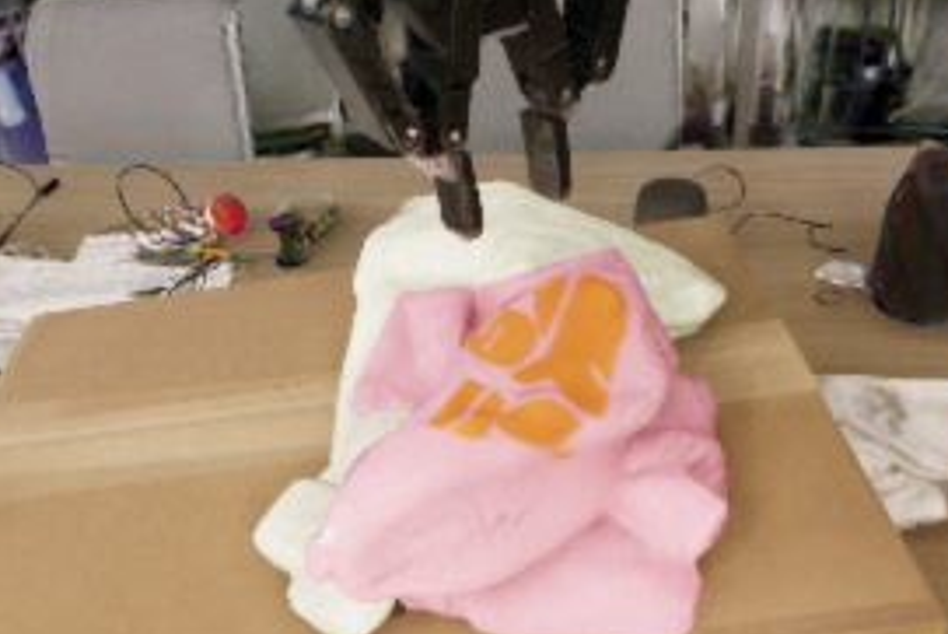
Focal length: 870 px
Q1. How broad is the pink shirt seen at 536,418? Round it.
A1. Approx. 8 inches

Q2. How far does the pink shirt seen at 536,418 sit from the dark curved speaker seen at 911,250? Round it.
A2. Approx. 27 inches

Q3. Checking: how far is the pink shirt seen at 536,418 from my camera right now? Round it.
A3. Approx. 13 inches

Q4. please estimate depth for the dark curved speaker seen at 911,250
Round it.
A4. Approx. 34 inches

